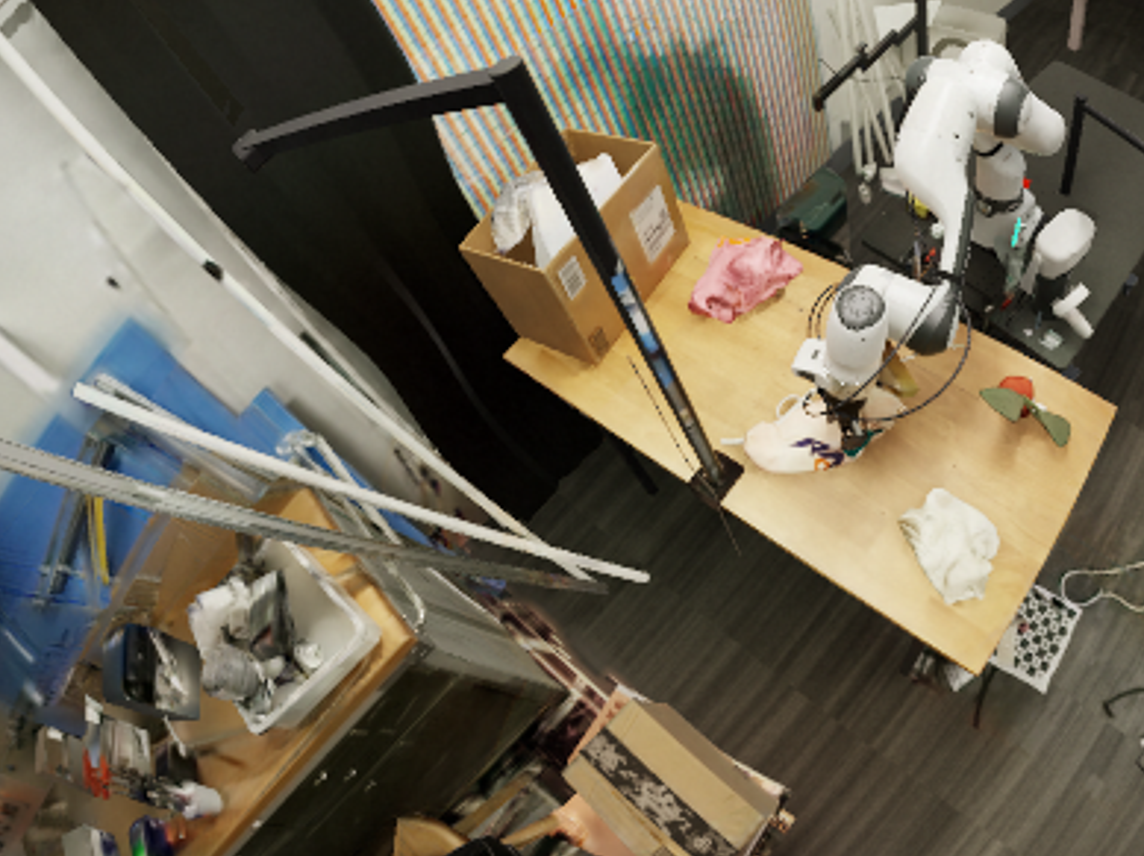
1. Say which is more distant from the camera: the crumpled pink cloth located at (766, 263) or the cardboard box located at (666, 786).
The crumpled pink cloth.
2. How far off is the white cloth located at (933, 533) from whoever took this picture, in inches? No need to be exact.
40 inches.
3. Tell me the distance between the crumpled pink cloth located at (766, 263) and the white cloth located at (933, 533). In inches, please. No need to be exact.
26 inches.
4. How long is the crumpled pink cloth located at (766, 263) physically, in inches? No need to be exact.
10 inches.
